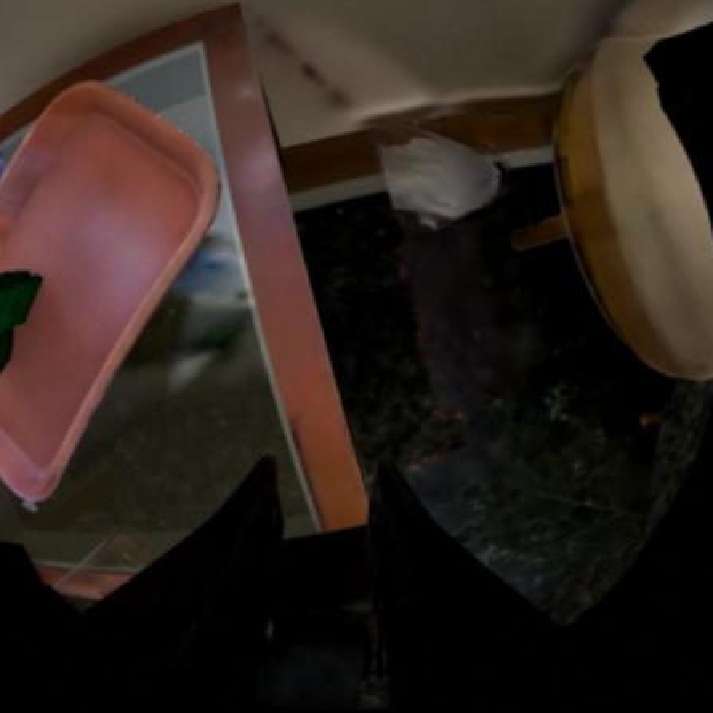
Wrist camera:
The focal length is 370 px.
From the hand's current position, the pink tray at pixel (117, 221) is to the left.
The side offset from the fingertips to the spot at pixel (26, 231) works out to 12.0 inches to the left.
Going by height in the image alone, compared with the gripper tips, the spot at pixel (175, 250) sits higher.
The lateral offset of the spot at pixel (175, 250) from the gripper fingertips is 4.9 inches to the left.
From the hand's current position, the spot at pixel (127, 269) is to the left.
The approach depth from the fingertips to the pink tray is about 8.6 inches.
